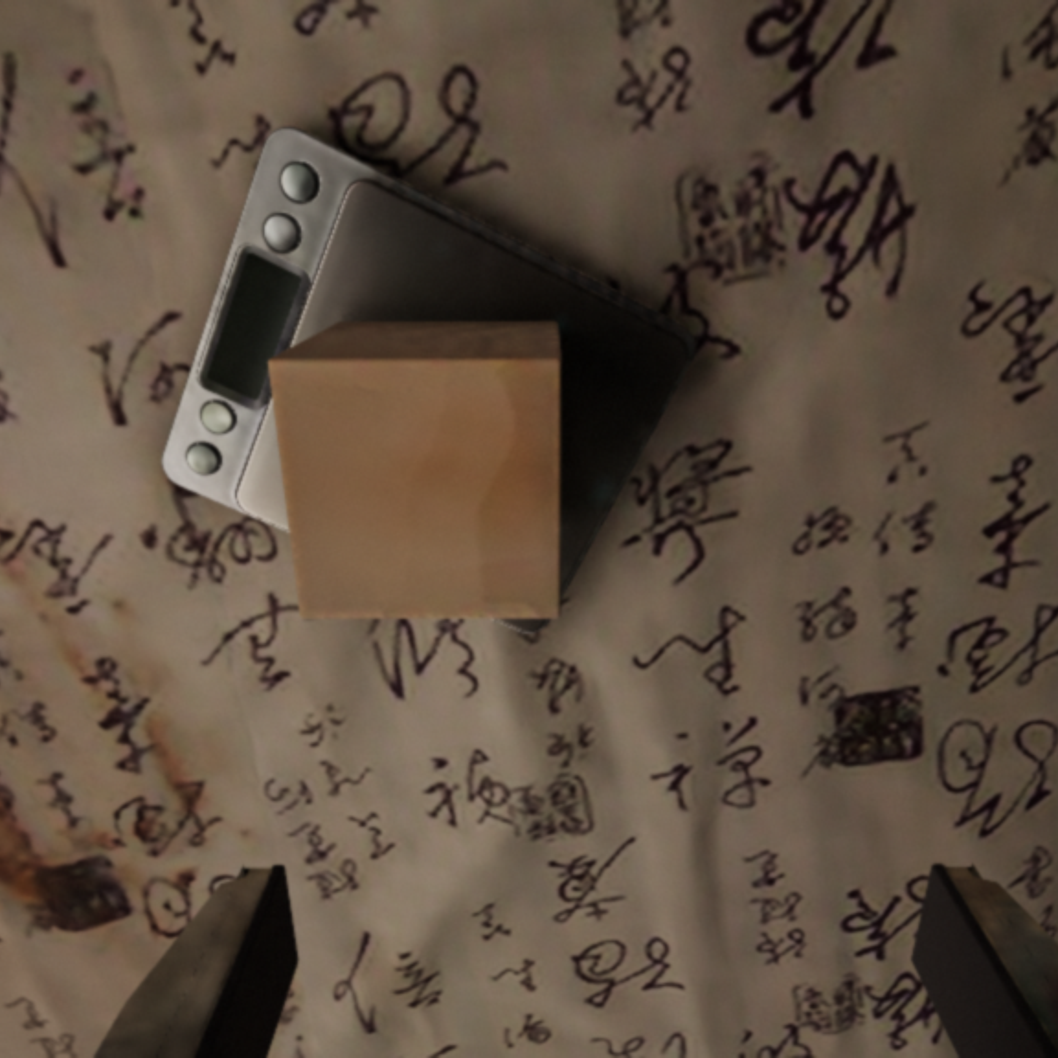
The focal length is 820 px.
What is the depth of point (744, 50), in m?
0.21
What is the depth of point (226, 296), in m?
0.22
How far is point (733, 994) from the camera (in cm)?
33.8
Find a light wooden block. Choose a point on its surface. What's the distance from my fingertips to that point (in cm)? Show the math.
Where the fingertips would meet: at (598, 817), depth ≈ 14.5 cm
Light wooden block: at (414, 445), depth ≈ 17.1 cm
Forward = object depth - fingertip depth = 17.1 - 14.5 = 2.6 cm
Right of the fingertips ≈ -3.7 cm
Down from the fingertips ≈ -6.9 cm
Distance = √(forward² + right² + down²) = √(2.6² + (-3.7)² + (-6.9)²) = 8.2 cm
